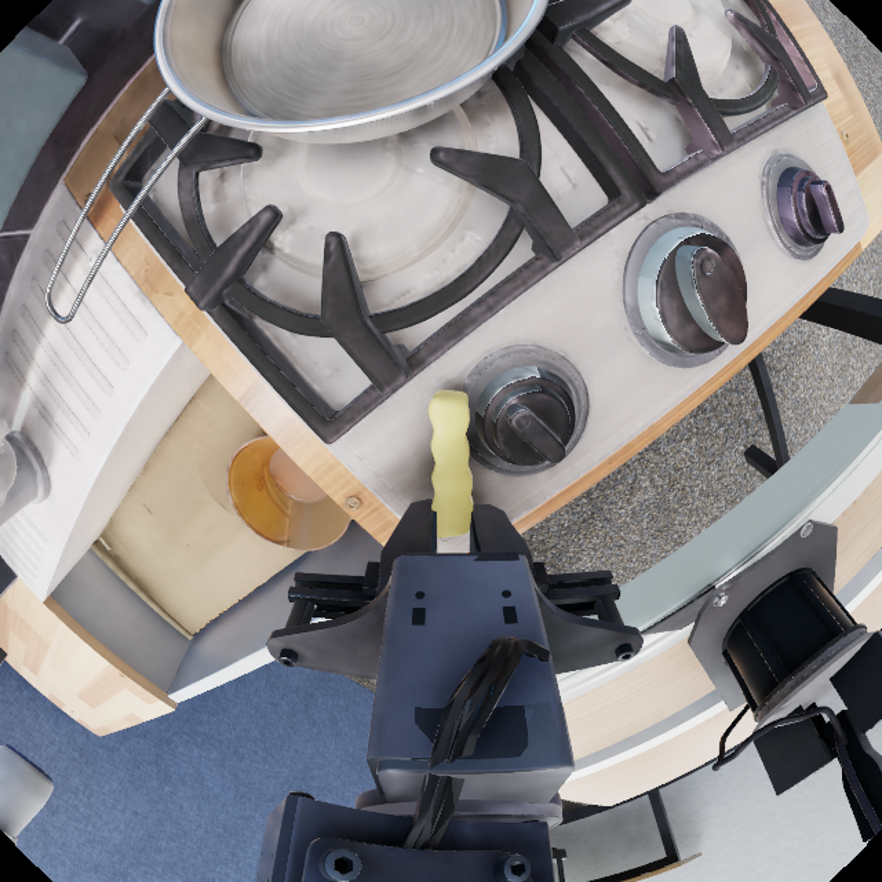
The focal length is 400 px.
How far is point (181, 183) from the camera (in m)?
0.09
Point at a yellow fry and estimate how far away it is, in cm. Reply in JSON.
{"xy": [458, 488], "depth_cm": 13.5}
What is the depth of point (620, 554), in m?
0.88
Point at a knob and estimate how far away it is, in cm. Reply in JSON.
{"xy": [525, 415], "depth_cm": 11.9}
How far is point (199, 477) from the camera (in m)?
0.27
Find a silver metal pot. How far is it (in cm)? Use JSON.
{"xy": [229, 75], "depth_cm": 7.3}
